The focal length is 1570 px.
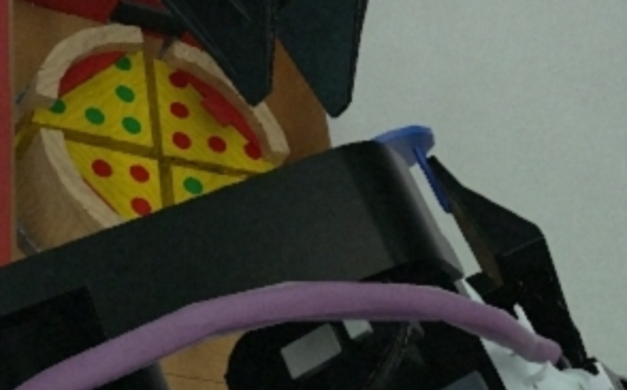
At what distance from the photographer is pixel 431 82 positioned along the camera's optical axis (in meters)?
1.099

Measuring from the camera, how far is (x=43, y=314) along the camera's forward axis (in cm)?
30.8

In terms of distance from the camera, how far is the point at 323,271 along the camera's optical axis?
0.307 m

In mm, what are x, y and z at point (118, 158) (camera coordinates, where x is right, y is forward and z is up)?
(-105, 845, 20)

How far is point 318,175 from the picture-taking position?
317 millimetres

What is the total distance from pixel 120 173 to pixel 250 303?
59.6 centimetres

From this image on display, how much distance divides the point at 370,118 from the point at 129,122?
225 mm

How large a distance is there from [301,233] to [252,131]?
0.595m

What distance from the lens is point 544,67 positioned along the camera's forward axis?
1.183 meters

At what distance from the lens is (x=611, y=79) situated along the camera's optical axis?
1221 mm

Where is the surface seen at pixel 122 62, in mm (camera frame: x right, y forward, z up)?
(-108, 889, 75)

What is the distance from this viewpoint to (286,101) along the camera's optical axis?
963 millimetres

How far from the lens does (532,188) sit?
3.571ft

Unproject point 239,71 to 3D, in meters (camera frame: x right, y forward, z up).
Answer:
(-0.033, 0.694, 0.055)

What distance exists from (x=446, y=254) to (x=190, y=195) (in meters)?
0.544

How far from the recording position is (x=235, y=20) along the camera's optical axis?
69.5 cm

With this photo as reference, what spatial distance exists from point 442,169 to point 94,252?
39.3 centimetres

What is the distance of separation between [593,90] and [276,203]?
0.917 m
